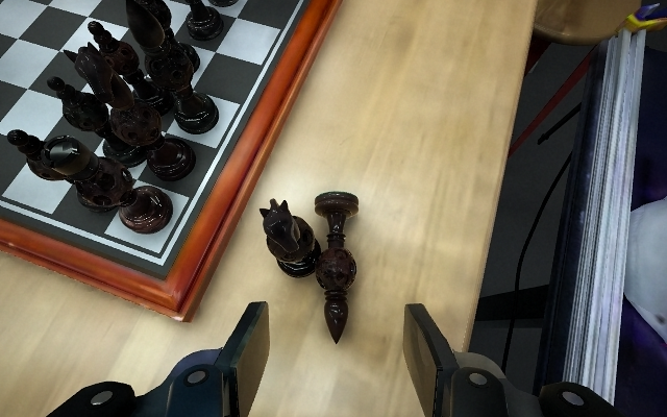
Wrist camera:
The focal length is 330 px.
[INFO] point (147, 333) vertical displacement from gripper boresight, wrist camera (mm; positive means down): 49
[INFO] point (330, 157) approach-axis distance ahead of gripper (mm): 137
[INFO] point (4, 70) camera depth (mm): 253
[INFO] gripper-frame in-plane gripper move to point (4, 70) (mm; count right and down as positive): -257, -124
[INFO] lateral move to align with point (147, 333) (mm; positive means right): -119
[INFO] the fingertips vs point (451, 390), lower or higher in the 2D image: higher
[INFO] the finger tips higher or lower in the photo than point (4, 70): lower
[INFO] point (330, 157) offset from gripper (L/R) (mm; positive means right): -3
